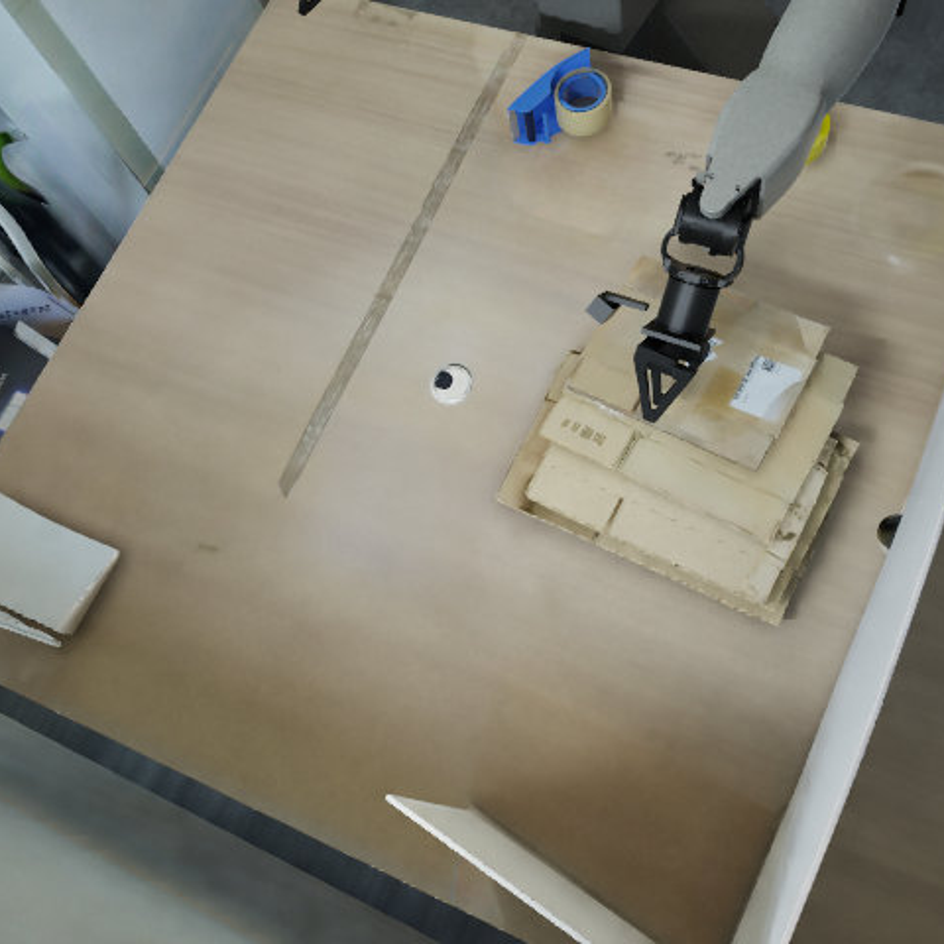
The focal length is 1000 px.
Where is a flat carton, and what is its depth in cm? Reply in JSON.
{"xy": [722, 494], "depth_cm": 116.4}
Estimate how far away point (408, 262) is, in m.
1.456
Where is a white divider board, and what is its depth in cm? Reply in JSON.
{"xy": [775, 915], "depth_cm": 81.3}
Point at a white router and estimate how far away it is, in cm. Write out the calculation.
Pixel: (56, 567)
Edges: (1, 605), (45, 517)
Span in the image = √((45 - 1)² + (605 - 517)²) = 98 px
Real span ≈ 13.3 cm
Depth = focal length · real span / span in the image = 1000 · 13.3 / 98 = 135.7 cm
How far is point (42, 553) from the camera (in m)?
1.348
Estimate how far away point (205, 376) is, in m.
1.440
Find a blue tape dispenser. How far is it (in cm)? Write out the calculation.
Pixel: (547, 117)
Edges: (511, 137), (609, 78)
Span in the image = √((609 - 511)² + (137 - 78)²) = 114 px
Real span ≈ 16.3 cm
Depth = focal length · real span / span in the image = 1000 · 16.3 / 114 = 143.0 cm
